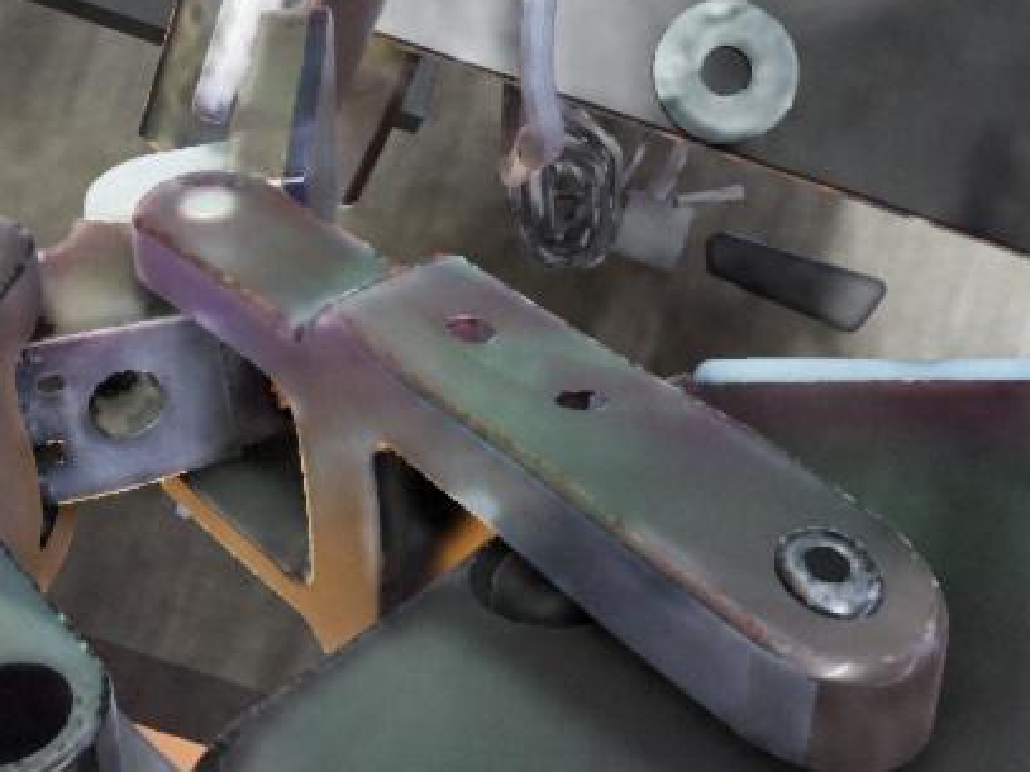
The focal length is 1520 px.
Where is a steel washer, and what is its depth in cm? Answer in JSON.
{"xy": [707, 122], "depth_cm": 22.1}
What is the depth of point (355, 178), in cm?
25.9
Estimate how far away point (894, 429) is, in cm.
9.2
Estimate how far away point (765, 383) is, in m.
0.10
